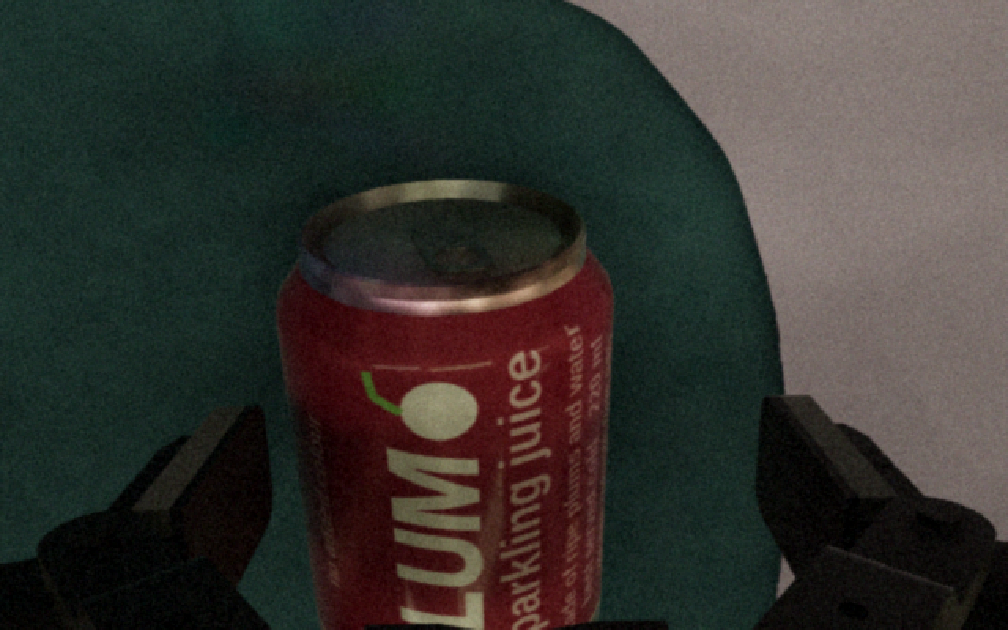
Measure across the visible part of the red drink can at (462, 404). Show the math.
Actual span ≈ 5.5 cm
Edge pixels: (288, 404), (609, 404)
Apparent span = 609 − 288 = 321 px
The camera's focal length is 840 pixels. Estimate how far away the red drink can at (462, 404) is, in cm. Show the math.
Depth = focal length × actual span ÷ apparent span = 840 × 5.5 ÷ 321 = 14.4 cm
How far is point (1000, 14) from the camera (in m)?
0.160
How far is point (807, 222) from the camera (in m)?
0.177
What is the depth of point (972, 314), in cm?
18.7
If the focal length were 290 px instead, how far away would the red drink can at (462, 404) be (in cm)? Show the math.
Depth = focal length × actual span ÷ apparent span = 290 × 5.5 ÷ 321 = 5.0 cm
